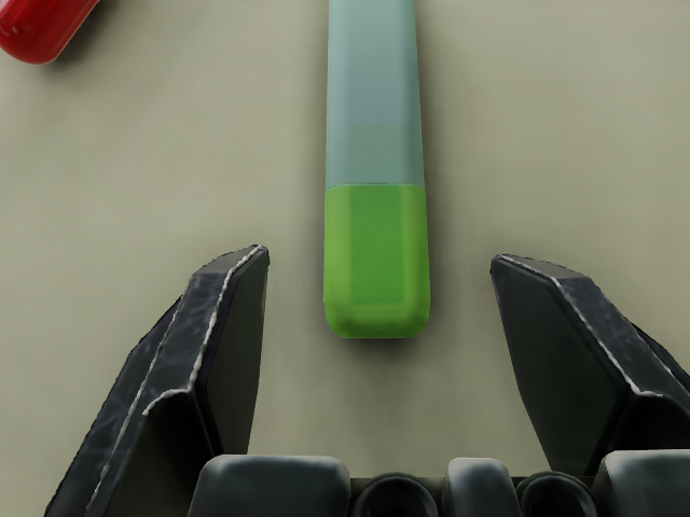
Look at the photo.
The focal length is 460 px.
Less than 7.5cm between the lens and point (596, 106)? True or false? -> false
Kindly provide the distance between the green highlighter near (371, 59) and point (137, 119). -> ~7.2cm
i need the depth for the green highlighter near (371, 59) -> ~12.4cm
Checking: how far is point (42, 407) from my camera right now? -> ~12.0cm
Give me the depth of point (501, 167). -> ~13.2cm
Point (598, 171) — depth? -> ~13.1cm
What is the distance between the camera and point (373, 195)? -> ~11.5cm
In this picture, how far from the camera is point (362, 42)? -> ~12.5cm
